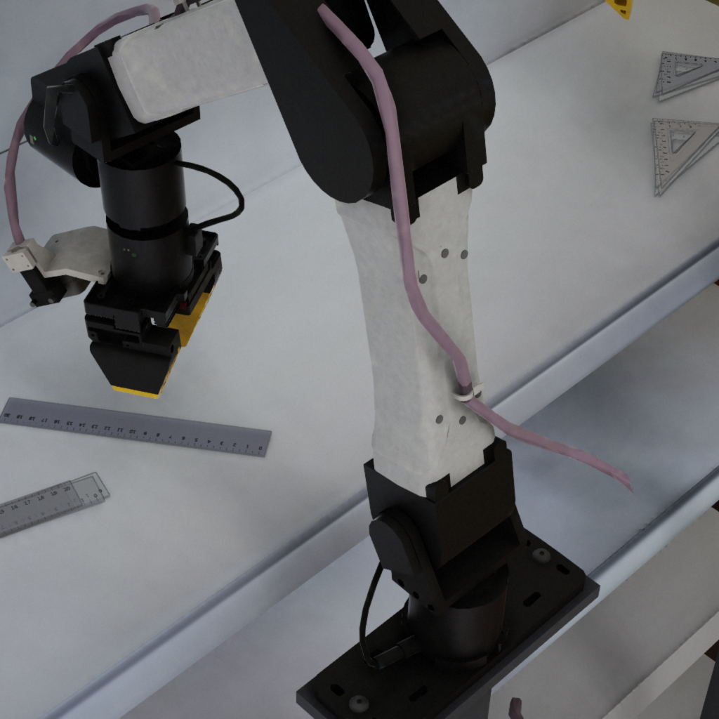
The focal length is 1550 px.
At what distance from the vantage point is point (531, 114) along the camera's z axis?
1527mm

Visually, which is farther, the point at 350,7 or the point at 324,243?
the point at 324,243

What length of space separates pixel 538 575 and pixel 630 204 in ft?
1.582

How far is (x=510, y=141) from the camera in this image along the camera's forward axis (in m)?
1.492

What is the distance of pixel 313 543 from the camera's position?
1117 mm

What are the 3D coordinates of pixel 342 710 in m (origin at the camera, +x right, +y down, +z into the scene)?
(-0.011, 0.220, 0.970)

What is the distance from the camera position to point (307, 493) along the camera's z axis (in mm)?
1147

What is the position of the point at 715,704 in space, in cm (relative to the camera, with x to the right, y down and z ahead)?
(37.2, 36.1, 162.0)

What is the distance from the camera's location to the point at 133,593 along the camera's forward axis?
1074 mm

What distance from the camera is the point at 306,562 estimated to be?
1.116 meters

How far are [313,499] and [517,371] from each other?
0.215 m

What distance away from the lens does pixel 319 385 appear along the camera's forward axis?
1234mm

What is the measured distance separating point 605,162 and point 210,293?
0.484 metres

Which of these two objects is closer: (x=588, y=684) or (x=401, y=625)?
(x=401, y=625)

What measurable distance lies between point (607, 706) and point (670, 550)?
0.270 metres

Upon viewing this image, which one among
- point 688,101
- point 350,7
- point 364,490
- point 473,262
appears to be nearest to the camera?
point 350,7

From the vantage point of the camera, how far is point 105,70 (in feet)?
3.131
